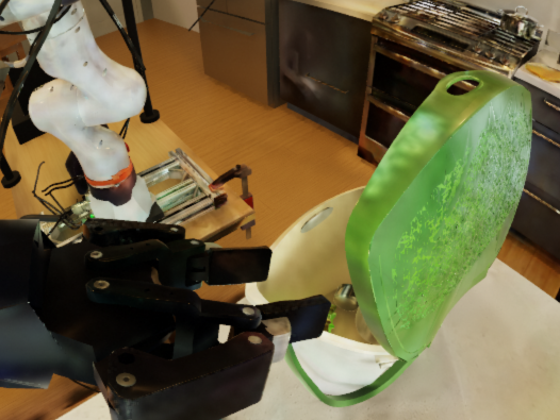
Find the distance between the spot at (x=1, y=127) and the camera. (in inches) A rough figure will do. Return JSON.
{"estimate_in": 7}
How far does the camera sit from the spot at (x=322, y=383)? (in inches) A rough figure will do. Return JSON.
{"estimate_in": 18}
What is the distance between the camera and the drawer at pixel (x=552, y=214)? (in inches) A rough figure will do. Return JSON.
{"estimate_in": 60}
which one closer to camera, the spot at (x=310, y=224) or the spot at (x=141, y=418)? Return JSON.
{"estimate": "spot at (x=141, y=418)"}
Camera distance of the spot at (x=491, y=172)? (in inches) A rough figure will do. Return JSON.
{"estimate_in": 10}
Estimate depth: the spot at (x=121, y=144). (in inches) A rough figure will do. Return JSON.
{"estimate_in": 30}
Depth estimate for the spot at (x=517, y=404), please. (in inches) A rough figure will do. Return JSON.
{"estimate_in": 18}
